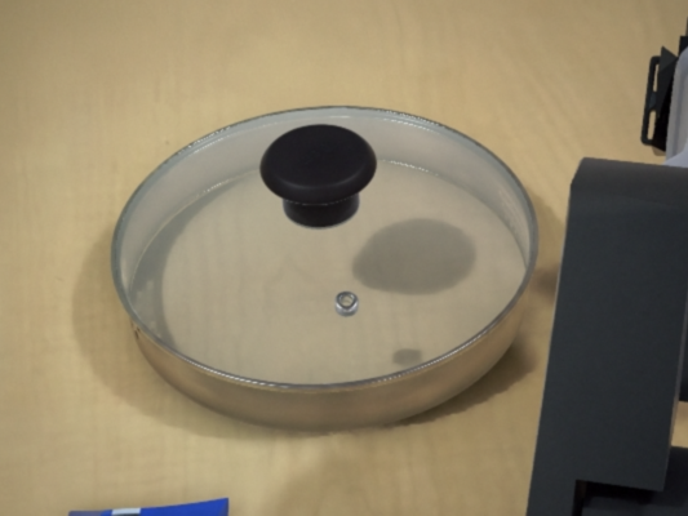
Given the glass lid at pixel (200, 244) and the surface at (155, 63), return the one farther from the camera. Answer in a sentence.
When the glass lid at pixel (200, 244) and the surface at (155, 63) are compared by camera distance, the farther is the surface at (155, 63).
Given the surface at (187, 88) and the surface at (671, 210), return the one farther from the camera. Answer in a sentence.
When the surface at (187, 88) and the surface at (671, 210) are compared by camera distance, the farther is the surface at (187, 88).
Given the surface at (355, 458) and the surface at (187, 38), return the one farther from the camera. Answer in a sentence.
When the surface at (355, 458) and the surface at (187, 38) are compared by camera distance, the farther is the surface at (187, 38).
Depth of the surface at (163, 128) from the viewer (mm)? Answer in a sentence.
The surface at (163, 128) lies at roughly 1002 mm from the camera.
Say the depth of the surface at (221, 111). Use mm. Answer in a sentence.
The distance between the lens and the surface at (221, 111) is 1010 mm.
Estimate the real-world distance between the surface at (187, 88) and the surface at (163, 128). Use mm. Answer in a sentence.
Measured in 3D, the distance from the surface at (187, 88) to the surface at (163, 128) is 38 mm.
